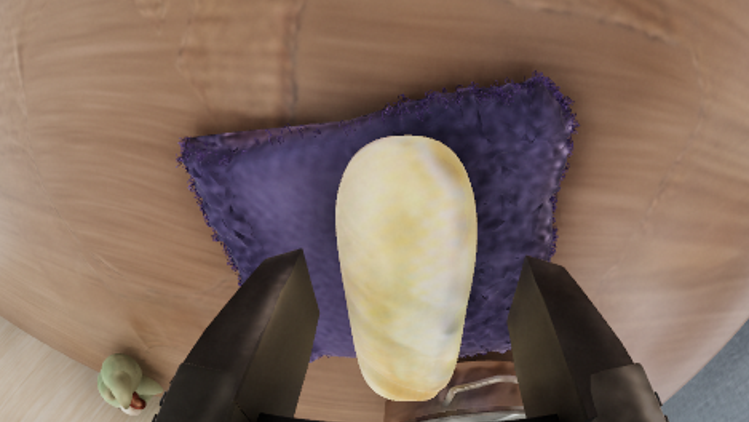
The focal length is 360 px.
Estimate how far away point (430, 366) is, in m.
0.097
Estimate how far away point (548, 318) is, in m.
0.063
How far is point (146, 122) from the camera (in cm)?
9.4
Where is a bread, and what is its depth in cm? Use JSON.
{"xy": [396, 250], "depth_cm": 7.2}
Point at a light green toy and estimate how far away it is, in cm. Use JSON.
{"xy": [128, 376], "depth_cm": 16.5}
